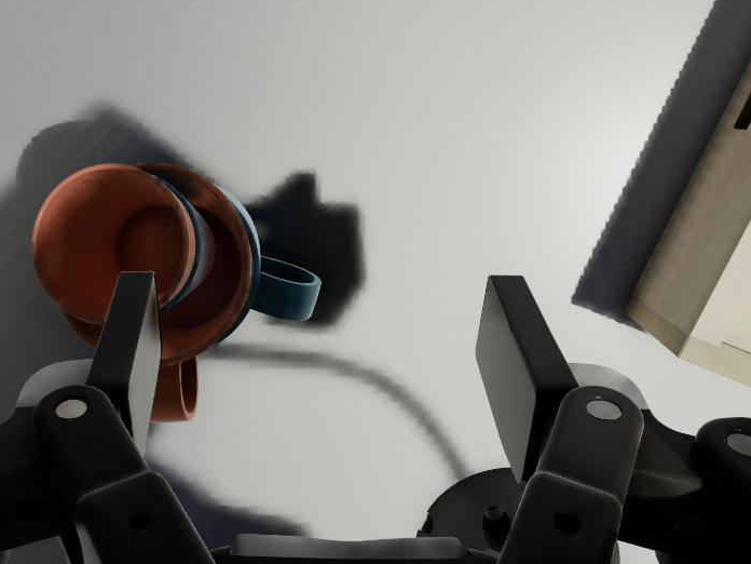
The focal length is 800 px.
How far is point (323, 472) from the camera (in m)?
0.303
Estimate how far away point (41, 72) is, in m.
0.290
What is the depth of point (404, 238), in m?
0.283
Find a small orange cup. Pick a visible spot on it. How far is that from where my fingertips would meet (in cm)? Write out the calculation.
Where the fingertips would meet: at (317, 295), depth ≈ 17.4 cm
Small orange cup: at (68, 235), depth ≈ 22.0 cm
Ahead = object depth - fingertip depth = 22.0 - 17.4 = 4.6 cm
Right of the fingertips ≈ -6.6 cm
Down from the fingertips ≈ -1.4 cm
Total distance = √(ahead² + right² + down²) = √(4.6² + (-6.6)² + (-1.4)²) = 8.2 cm
